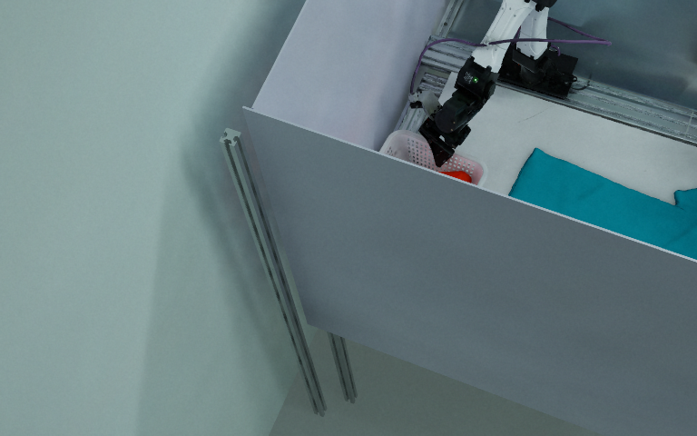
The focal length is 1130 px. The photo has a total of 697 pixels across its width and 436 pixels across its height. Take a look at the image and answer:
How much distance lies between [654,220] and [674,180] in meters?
0.127

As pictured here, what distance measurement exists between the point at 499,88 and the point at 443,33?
0.229 meters

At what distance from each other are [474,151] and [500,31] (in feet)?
1.308

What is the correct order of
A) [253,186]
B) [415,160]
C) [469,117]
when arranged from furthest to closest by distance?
1. [415,160]
2. [469,117]
3. [253,186]

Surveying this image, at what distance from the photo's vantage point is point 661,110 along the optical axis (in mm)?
2824

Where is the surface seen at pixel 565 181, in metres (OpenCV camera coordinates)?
(0.528, -0.089, 2.743)

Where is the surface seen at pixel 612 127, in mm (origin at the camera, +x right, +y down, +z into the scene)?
(657, -225, 2815)

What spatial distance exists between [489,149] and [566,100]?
24.7 cm

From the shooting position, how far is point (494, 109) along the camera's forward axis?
2.867 meters

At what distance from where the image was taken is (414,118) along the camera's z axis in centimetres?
289.0

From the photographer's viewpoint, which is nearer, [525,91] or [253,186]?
[253,186]

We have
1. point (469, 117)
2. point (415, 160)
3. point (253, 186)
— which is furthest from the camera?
point (415, 160)

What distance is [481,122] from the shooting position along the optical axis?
2.853 meters

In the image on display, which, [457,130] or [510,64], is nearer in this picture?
[457,130]

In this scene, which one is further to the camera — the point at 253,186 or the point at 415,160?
the point at 415,160

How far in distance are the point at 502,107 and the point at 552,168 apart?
0.220m

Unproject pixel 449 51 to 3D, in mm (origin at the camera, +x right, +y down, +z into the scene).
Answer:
(265, -437, 2959)

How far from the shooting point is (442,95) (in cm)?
289.9

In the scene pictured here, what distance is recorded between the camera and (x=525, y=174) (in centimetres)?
276.0

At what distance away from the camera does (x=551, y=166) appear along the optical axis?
9.057 feet

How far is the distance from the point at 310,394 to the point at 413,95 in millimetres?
970

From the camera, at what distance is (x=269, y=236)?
7.591 feet

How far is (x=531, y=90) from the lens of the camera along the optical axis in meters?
2.883
